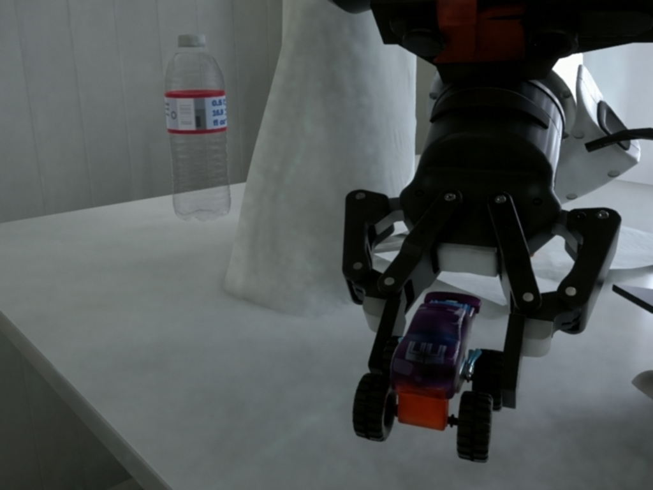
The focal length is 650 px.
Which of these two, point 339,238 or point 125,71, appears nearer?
point 339,238

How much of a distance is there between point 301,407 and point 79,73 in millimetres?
1017

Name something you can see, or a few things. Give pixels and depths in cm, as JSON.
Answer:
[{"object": "purple toy car", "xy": [435, 340], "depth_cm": 25.3}, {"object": "water bottle", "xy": [196, 72], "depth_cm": 65.8}]

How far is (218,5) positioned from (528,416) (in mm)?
1189

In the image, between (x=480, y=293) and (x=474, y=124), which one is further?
(x=480, y=293)

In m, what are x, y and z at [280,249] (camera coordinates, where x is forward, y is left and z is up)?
(0.499, 0.035, -0.004)

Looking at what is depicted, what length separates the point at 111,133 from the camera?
1.238m

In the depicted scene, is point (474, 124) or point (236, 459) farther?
point (474, 124)

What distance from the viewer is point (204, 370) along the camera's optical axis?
387mm

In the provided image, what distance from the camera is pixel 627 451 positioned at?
30.6 cm

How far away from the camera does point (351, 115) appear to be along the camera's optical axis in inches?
19.47

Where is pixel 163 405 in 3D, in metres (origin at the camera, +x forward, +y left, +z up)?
(0.350, 0.088, -0.086)

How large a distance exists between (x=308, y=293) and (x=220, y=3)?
1016 millimetres

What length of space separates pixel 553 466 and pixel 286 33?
376 mm

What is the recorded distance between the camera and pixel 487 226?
1.062 feet

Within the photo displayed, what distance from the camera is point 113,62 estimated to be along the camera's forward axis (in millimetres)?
1210

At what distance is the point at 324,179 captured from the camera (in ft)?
1.635

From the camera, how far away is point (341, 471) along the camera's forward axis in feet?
0.966
